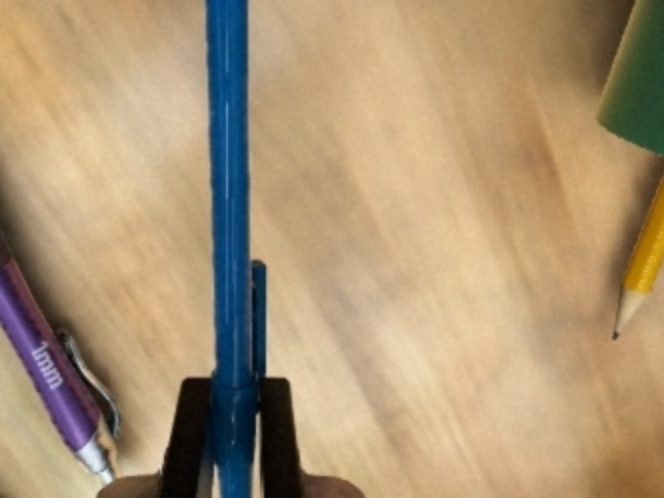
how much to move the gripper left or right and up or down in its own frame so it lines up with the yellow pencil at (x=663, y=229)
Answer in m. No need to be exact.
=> 0.11 to the right, 0.03 up
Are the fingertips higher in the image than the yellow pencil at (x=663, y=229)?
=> no
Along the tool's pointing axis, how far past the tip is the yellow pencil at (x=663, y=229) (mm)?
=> 36
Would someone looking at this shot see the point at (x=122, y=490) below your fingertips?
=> yes
